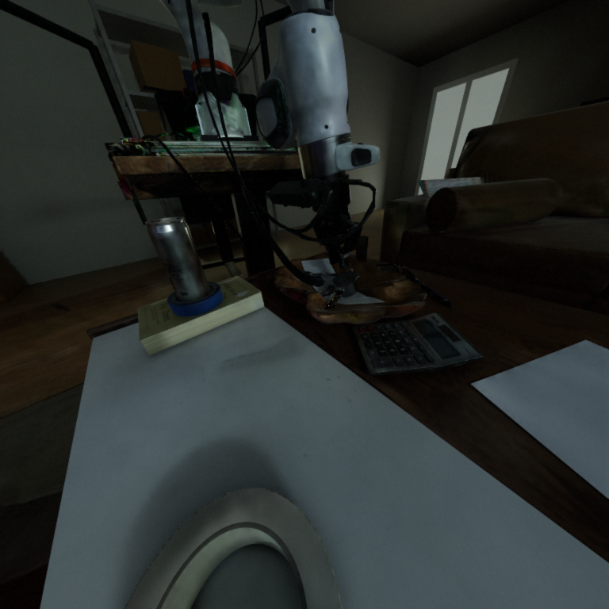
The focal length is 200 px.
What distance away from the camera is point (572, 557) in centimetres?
13.3

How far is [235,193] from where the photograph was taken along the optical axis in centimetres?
60.8

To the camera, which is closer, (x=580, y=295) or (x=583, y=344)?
(x=583, y=344)

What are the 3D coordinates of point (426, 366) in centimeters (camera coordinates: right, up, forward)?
(15.2, -7.8, 25.4)

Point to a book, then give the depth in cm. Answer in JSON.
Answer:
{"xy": [153, 338], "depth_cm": 32.5}

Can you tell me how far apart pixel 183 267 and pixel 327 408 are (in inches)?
11.97

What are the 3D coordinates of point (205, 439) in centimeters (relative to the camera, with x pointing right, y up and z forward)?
(-10.3, -14.1, 21.2)

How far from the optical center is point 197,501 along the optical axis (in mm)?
170

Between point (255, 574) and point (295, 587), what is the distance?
27mm

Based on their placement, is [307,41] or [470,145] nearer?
[307,41]

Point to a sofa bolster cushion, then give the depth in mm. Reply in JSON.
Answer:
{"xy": [468, 205], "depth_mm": 751}

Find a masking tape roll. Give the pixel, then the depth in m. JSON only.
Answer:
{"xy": [253, 523], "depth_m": 0.129}

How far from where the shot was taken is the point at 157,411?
244 millimetres

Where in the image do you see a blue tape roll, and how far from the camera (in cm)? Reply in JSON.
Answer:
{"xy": [204, 304], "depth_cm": 36.3}

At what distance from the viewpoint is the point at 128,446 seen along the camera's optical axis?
0.21m

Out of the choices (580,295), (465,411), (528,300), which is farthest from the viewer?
(580,295)

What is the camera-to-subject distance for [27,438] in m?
0.64

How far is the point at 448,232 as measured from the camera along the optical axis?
35.17 inches

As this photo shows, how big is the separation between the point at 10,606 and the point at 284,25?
3.407 feet

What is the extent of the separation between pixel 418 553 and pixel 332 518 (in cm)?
5.9

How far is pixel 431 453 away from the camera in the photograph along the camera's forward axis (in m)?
0.19

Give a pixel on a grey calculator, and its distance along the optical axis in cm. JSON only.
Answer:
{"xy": [392, 353], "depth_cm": 27.6}

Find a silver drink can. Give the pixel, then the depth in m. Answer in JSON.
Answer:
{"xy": [170, 245], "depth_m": 0.310}
